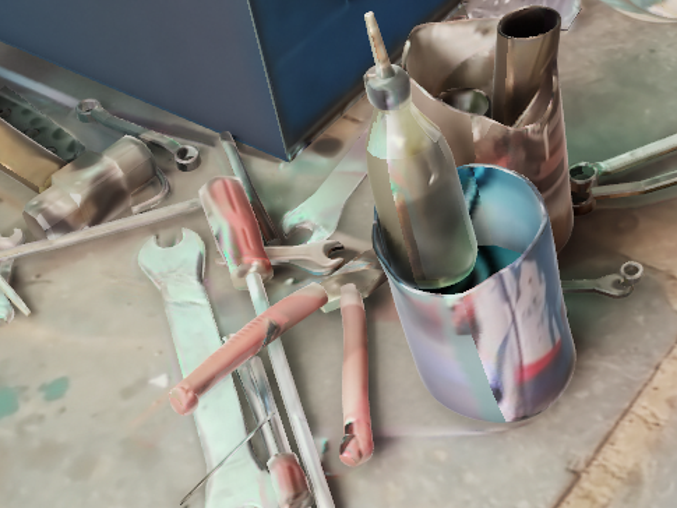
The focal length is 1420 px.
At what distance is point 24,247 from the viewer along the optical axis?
991 millimetres

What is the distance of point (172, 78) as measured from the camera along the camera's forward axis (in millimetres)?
1068

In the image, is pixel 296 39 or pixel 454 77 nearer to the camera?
pixel 454 77

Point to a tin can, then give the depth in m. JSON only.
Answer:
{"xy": [496, 355], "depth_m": 0.780}

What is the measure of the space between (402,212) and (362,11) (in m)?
0.31

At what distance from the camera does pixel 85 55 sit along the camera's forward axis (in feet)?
3.71

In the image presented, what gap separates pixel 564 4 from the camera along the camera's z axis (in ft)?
3.59

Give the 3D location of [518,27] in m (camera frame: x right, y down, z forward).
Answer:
(0.112, -0.141, 0.875)

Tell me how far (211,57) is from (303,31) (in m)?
0.07

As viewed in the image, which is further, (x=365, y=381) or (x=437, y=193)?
(x=365, y=381)

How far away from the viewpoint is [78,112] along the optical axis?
3.624 ft

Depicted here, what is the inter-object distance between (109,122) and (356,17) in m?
0.21

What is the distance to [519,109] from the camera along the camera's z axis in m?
0.87

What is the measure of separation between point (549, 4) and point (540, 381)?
39.0cm

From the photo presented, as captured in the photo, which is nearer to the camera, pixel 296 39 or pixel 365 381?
pixel 365 381

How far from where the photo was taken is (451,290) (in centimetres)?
82.2

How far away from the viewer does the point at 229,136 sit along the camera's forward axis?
3.464ft

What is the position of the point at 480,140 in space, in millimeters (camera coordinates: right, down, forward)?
(84, -67, 835)
